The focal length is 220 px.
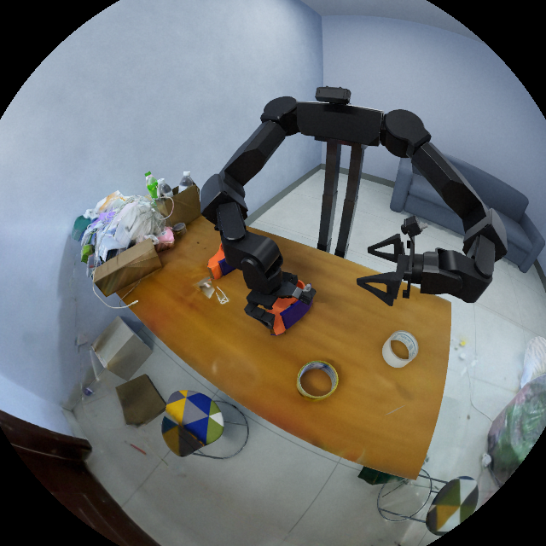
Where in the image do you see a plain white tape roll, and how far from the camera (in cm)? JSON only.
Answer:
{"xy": [396, 363], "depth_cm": 42.7}

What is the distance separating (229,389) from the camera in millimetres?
439

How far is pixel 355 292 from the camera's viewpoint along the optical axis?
61.5 centimetres

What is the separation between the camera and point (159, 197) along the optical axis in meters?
0.767

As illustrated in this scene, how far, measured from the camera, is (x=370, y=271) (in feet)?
2.194

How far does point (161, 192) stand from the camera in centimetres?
76.6

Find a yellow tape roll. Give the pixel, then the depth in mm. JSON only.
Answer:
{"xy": [333, 374], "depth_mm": 422}

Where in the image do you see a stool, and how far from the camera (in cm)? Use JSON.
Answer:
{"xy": [191, 427], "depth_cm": 61.4}

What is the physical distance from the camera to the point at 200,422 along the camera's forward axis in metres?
0.631

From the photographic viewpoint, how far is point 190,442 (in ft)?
1.883

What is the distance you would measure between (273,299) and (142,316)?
44.5 centimetres

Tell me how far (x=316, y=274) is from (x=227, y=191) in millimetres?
367

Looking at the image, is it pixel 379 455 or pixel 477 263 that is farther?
pixel 379 455

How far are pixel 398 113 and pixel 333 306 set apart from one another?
0.597 metres

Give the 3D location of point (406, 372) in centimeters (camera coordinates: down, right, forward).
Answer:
(24.8, 33.4, 42.8)

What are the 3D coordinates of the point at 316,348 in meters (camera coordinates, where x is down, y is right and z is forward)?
(0.186, 0.106, 0.503)

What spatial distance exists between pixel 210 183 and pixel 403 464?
85.6 centimetres

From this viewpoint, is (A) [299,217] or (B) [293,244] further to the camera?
(A) [299,217]

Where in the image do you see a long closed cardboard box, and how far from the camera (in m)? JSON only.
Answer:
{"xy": [121, 265], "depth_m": 0.612}

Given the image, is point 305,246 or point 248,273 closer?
point 248,273

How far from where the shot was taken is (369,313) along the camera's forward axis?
56.0 centimetres
